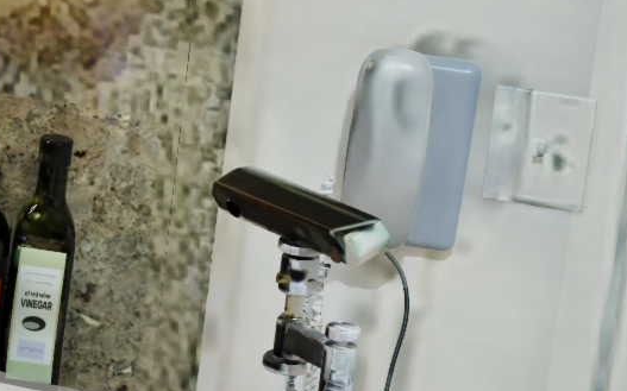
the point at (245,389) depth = 14.9 ft
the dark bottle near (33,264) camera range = 14.6 ft
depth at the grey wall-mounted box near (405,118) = 14.4 ft
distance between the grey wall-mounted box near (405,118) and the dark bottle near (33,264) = 1.2 ft
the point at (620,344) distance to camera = 14.7 ft
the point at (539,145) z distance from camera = 14.6 ft
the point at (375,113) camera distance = 14.4 ft
